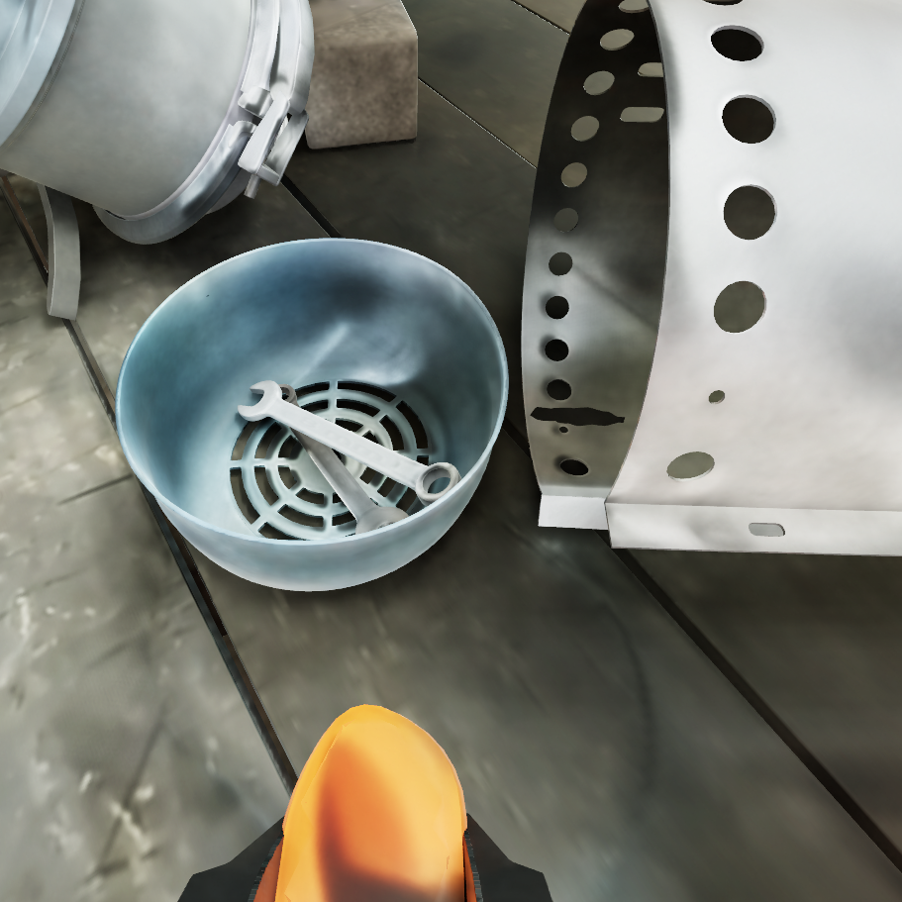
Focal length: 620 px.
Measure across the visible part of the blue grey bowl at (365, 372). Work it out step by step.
Real span ≈ 14.2 cm
Endpoints: (168, 518), (474, 292)
Span in the image = √((474 − 168)² + (518 − 292)²) = 380 px
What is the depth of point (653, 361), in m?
0.14
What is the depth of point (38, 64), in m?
0.23
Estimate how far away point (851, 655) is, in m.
0.23
